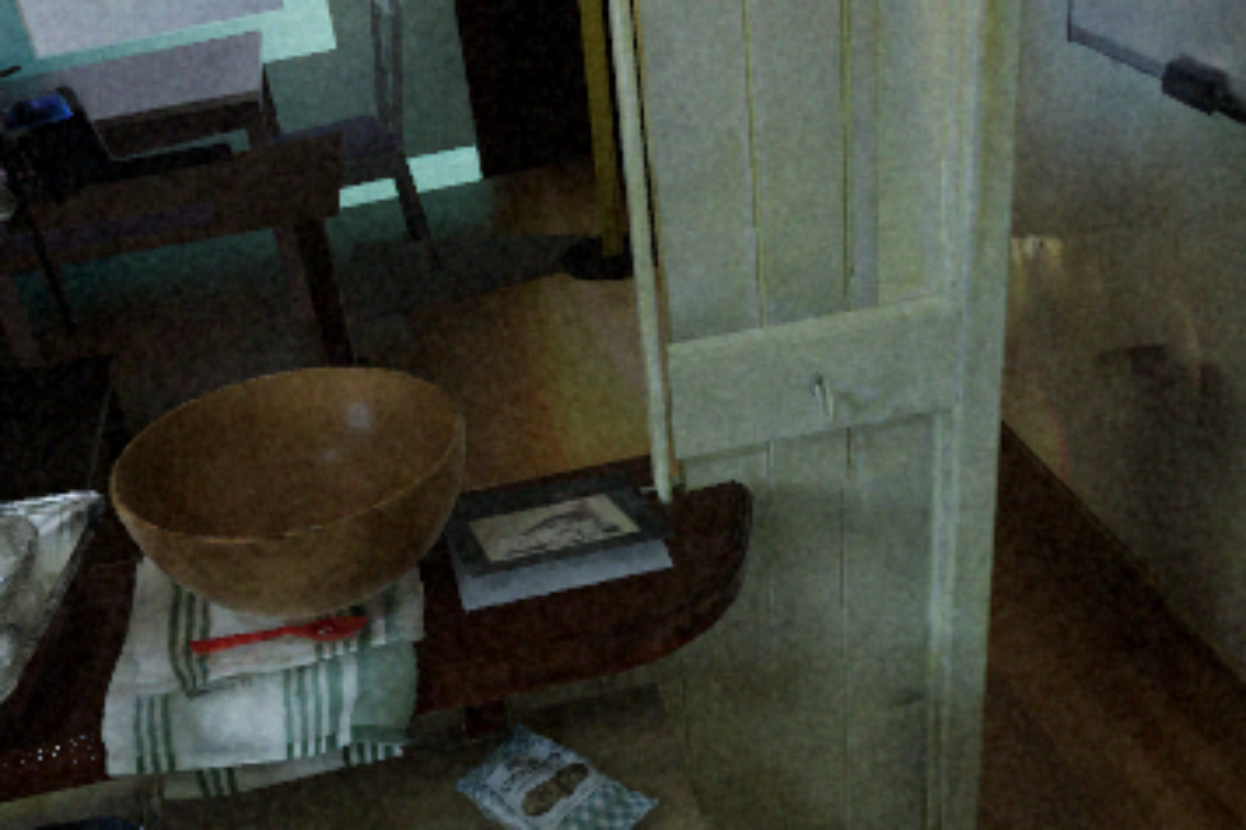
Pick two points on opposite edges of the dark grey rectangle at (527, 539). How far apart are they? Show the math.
True size ≈ 17.2 cm
Edges: (452, 556), (654, 512)
Size in pixels = √((654 − 452)² + (556 − 512)²) = 207 px
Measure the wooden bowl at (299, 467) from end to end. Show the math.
True size ≈ 25.6 cm
Edges: (131, 535), (464, 452)
Size in pixels = √((464 − 131)² + (535 − 452)²) = 343 px
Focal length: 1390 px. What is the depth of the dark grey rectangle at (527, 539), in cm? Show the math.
Depth = focal length × true size ÷ size in pixels = 1390 × 17.2 ÷ 207 = 115.5 cm
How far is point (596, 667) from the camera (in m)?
1.079
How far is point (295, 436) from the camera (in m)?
1.230
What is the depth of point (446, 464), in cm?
105.1
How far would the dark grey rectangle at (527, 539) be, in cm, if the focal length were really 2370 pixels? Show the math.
Depth = focal length × true size ÷ size in pixels = 2370 × 17.2 ÷ 207 = 196.9 cm
